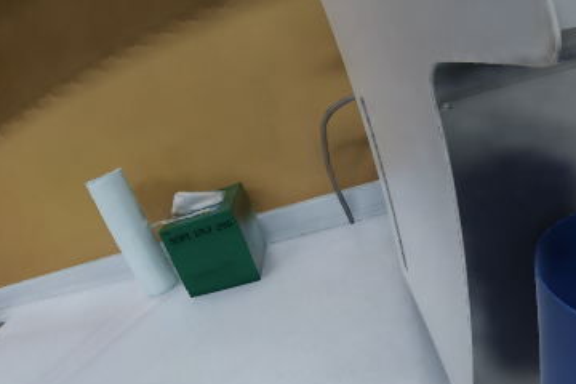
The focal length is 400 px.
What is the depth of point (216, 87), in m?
0.601
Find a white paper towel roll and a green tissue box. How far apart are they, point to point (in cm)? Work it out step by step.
White paper towel roll: at (128, 210), depth: about 59.4 cm
Green tissue box: at (239, 247), depth: about 54.7 cm
Difference in the image plane: about 18.0 cm
Depth difference = 59.4 - 54.7 = 4.7 cm
Straight-line distance = sqrt(difference in the image plane^2 + depth difference^2) = sqrt(18.0^2 + 4.7^2) = 18.6 cm
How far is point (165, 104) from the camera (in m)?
0.629
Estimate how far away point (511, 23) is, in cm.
6.3
